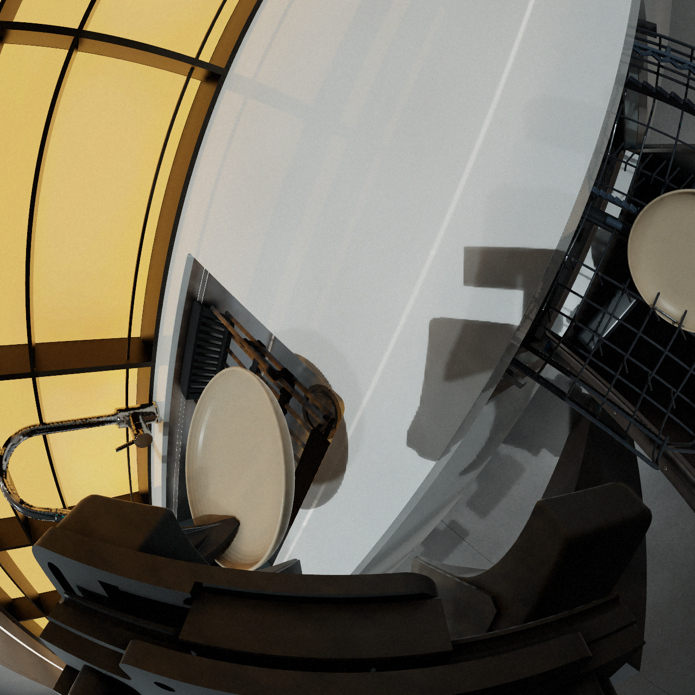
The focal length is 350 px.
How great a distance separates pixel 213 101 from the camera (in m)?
0.476

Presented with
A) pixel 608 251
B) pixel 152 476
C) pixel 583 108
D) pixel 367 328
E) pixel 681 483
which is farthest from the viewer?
pixel 152 476

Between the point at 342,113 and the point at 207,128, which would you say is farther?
the point at 207,128

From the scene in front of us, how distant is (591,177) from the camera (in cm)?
17.7

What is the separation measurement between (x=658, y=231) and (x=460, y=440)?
0.357m

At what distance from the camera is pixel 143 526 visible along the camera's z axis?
0.041 metres

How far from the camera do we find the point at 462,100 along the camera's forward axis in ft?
0.696

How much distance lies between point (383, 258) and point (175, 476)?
0.820 m

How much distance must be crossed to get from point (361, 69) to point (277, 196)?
170 mm

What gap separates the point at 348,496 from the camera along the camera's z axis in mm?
319

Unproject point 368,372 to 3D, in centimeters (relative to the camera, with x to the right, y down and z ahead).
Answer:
(1.8, 2.1, 29.3)

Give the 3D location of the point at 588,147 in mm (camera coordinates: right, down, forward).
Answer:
(154, -128, 159)

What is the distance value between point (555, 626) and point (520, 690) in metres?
0.012

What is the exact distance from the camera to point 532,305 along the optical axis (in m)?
0.210

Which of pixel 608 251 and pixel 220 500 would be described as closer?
pixel 220 500

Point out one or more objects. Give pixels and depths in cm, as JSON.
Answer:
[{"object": "beige plate", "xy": [259, 458], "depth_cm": 29.2}, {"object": "tap component", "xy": [143, 438], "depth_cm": 62.6}, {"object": "dishwasher rack", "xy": [603, 324], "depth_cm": 43.1}, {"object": "tap spout", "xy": [23, 509], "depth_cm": 37.9}]

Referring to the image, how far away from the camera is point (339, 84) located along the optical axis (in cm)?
29.2

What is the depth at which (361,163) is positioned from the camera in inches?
11.12
